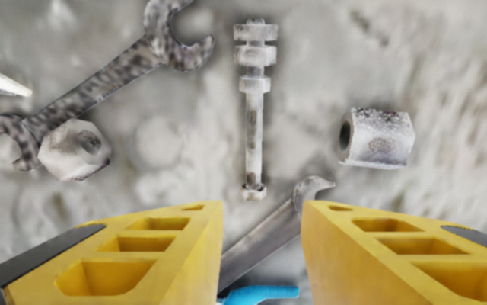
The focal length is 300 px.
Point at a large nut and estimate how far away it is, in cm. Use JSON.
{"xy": [369, 131], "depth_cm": 10.0}
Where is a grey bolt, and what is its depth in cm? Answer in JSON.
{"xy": [259, 85], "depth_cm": 10.5}
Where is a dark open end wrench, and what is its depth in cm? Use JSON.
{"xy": [161, 14], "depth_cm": 10.4}
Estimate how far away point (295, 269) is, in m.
0.15
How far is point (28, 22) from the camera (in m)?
0.11
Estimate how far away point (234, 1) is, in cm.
10.5
